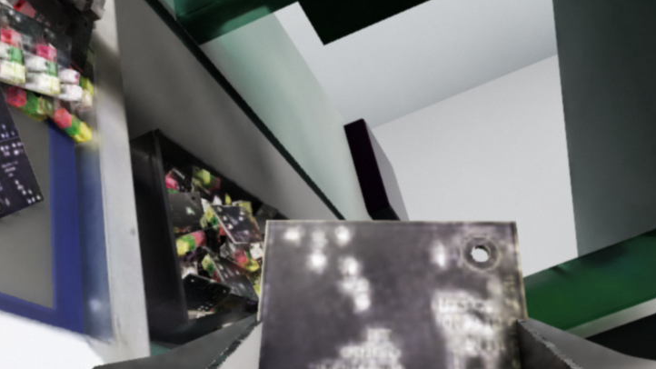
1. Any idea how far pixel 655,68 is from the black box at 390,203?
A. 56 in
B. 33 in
B. 33 in
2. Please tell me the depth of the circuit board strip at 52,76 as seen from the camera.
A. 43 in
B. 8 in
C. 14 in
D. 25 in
C. 14 in
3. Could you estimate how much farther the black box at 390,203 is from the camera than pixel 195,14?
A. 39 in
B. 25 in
B. 25 in
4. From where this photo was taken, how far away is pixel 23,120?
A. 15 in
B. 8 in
A. 15 in
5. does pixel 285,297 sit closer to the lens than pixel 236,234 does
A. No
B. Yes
B. Yes
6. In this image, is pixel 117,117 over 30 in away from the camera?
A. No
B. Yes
A. No
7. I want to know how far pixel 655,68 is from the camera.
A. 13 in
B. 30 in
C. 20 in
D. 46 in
C. 20 in
